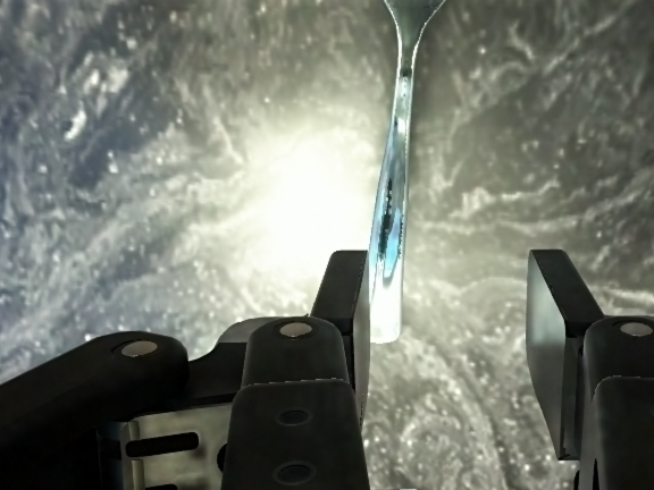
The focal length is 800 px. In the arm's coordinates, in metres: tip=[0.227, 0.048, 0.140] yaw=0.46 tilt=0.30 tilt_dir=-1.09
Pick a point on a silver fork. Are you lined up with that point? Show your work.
Silver fork: at (388, 319)
Going straight down, the gripper lands at: (435, 72)
Gap right in the image ≈ -0.017 m
Gap up in the image ≈ -0.093 m
Image right, in the arm's axes = (cos(yaw), sin(yaw)) = (cos(0.46), sin(0.46)) = (0.896, 0.444)
Image up, in the arm's axes = (-sin(yaw), cos(yaw)) = (-0.444, 0.896)
Move = gap right × image right + gap up × image up = -0.017 × (0.896, 0.444) + (-0.093) × (-0.444, 0.896) = (0.026, -0.091) m
Target = tip + move = (0.227, 0.048) + (0.026, -0.091) = (0.253, -0.043) m
Distance to move = √(0.026² + (-0.091)²) = 0.095 m
Lined up (within 0.02 m)? 0.095 ≥ 0.02, so no
